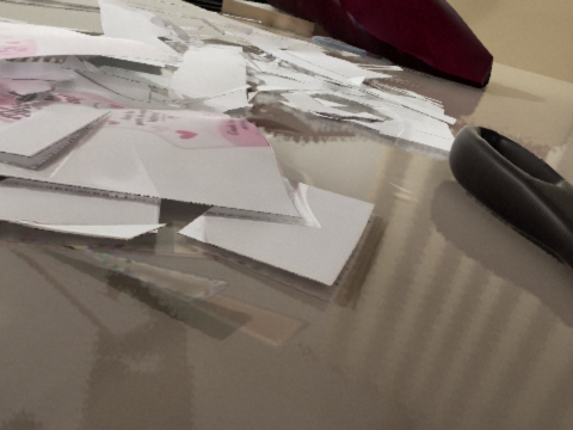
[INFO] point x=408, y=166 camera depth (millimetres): 198
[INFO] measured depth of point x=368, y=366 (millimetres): 85
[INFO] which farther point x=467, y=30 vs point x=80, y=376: point x=467, y=30
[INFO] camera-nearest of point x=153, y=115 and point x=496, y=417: point x=496, y=417
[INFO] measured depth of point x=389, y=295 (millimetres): 107
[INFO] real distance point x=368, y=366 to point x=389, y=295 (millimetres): 25
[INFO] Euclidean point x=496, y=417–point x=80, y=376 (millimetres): 61
